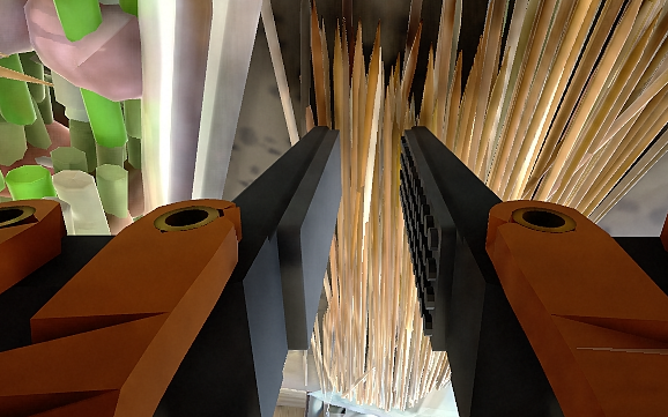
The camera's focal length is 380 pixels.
A straight line from the surface at [98, 320] to the skewer at [346, 117] would be 9 cm long.
Seen from the camera, the surface at [98, 320] lies at a depth of 3 cm.
The camera sees the skewer at [346, 117] at a depth of 11 cm.
The surface at [64, 205] lies at roughly 9 cm from the camera.
From the surface at [531, 35] to the surface at [376, 126] it is 5 cm.
Measured from the camera, the closer of the surface at [521, 280] and the surface at [423, 103] is the surface at [521, 280].
The surface at [376, 126] lies at roughly 11 cm from the camera.
